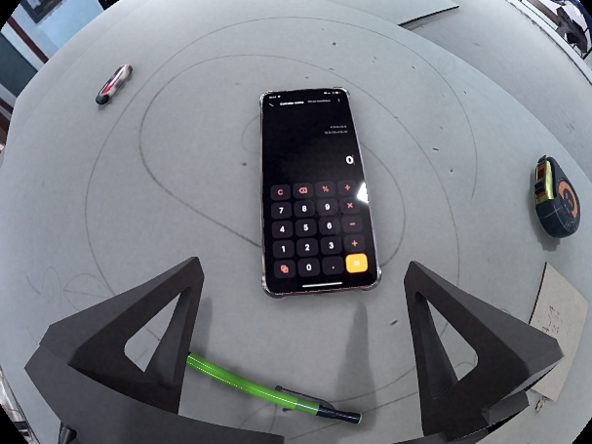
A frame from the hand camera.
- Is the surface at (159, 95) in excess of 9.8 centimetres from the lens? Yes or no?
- yes
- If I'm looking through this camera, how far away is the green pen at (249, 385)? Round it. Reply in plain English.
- That's 13 centimetres.
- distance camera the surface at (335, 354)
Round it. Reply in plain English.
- Estimated at 14 centimetres.
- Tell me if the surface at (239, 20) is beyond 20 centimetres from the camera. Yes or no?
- yes
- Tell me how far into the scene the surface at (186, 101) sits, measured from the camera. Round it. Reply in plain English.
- I'd estimate 21 centimetres.
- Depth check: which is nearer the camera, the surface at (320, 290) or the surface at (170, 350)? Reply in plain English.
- The surface at (170, 350) is in front.
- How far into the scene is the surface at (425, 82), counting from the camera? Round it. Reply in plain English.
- Roughly 20 centimetres.
